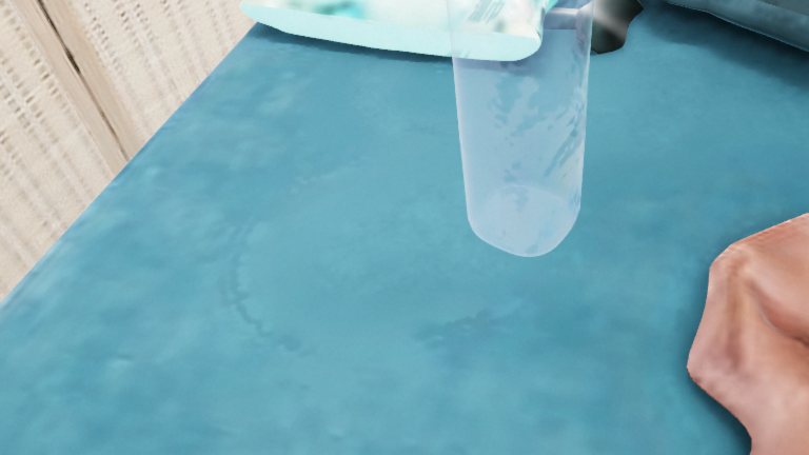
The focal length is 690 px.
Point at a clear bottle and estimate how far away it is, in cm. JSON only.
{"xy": [531, 60], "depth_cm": 24.0}
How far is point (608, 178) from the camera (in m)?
0.35
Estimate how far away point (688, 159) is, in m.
0.35
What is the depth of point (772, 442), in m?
0.23
